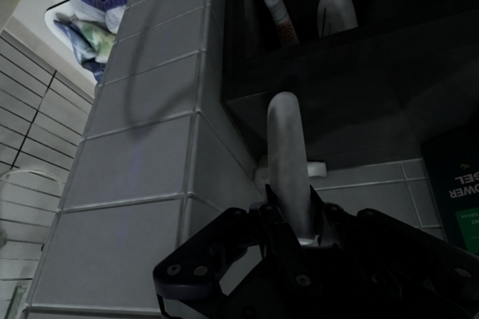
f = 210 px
In the wrist view, the vertical jog that puts the tool tip in line with the small white tube at (281,24) is 20 cm up.
Looking down the gripper's axis, the fingertips are behind the small white tube at (281,24) by 33 cm.
